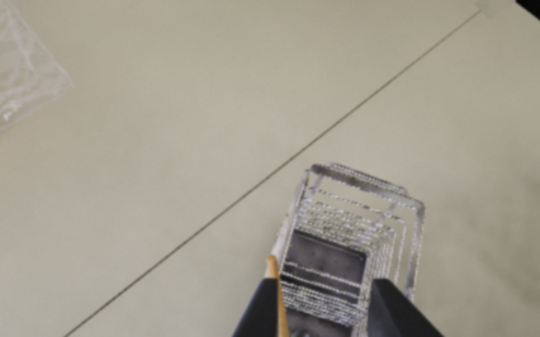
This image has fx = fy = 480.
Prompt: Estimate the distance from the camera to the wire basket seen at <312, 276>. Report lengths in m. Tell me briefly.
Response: It's 0.410m away.

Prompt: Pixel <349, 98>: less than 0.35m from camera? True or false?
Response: False

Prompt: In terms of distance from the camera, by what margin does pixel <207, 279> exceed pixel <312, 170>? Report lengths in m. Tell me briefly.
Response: Pixel <207, 279> sits 0.100m further back.

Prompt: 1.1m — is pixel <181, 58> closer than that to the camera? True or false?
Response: True

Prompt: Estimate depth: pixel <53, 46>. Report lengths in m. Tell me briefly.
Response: 0.502m from the camera.

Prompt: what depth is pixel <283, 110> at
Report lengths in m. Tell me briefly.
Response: About 0.509m.

